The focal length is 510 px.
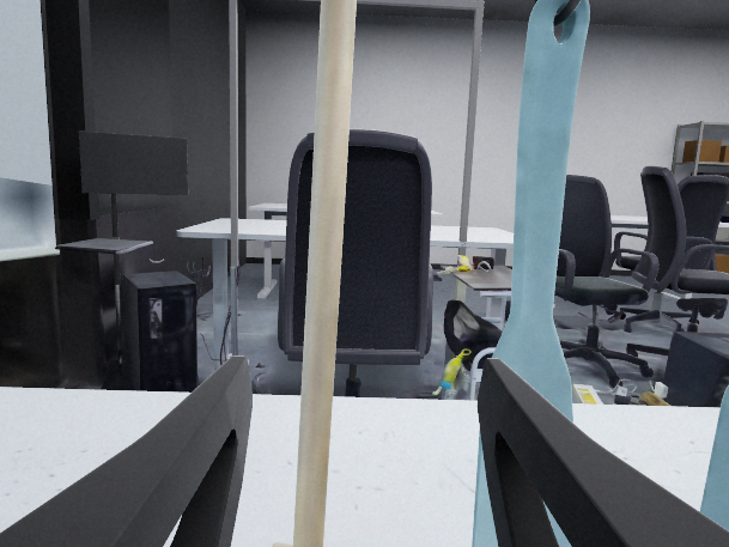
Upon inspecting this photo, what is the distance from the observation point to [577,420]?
533mm

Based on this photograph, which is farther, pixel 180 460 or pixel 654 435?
pixel 654 435

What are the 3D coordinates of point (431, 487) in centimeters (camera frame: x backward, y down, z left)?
(-40.5, 16.8, -5.3)

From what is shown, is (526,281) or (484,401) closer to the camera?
(484,401)

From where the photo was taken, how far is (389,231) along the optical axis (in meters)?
1.590

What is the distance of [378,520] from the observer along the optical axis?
36.4 cm

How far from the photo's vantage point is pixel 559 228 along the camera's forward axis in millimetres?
205

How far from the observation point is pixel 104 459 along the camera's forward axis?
426 millimetres

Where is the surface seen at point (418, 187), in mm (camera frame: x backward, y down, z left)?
(-1541, -258, -161)

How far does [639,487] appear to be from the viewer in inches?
2.53

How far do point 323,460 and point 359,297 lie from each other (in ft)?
4.537

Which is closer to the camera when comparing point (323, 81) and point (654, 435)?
point (323, 81)

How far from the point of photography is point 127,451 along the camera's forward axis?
70mm

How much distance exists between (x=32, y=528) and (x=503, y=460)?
7.6cm

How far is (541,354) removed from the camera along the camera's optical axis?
21.2cm

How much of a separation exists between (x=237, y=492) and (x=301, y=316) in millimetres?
1557

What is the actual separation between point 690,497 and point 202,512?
0.444 metres
